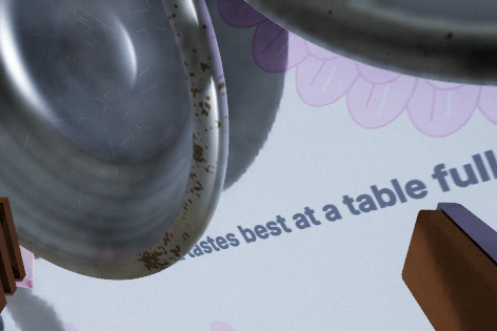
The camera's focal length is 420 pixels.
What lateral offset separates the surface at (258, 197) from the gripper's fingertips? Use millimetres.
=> right: 21
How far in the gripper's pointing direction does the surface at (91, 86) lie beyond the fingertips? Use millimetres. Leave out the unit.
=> 145
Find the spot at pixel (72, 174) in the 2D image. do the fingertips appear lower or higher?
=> lower
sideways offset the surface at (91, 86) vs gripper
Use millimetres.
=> left: 60
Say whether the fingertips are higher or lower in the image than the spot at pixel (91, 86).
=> lower
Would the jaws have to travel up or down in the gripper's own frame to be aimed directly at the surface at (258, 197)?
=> down
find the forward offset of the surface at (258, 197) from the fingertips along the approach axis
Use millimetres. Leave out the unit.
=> 114
